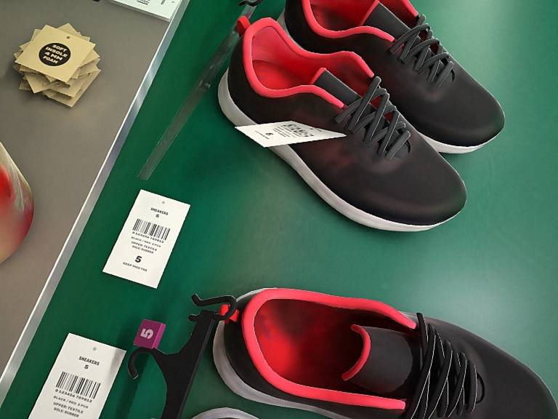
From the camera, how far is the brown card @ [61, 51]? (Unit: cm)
42.9 centimetres
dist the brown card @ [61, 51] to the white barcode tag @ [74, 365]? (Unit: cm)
26.4 centimetres
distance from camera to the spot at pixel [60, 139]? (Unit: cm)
42.8 centimetres
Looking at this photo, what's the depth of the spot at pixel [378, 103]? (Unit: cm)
45.5 centimetres
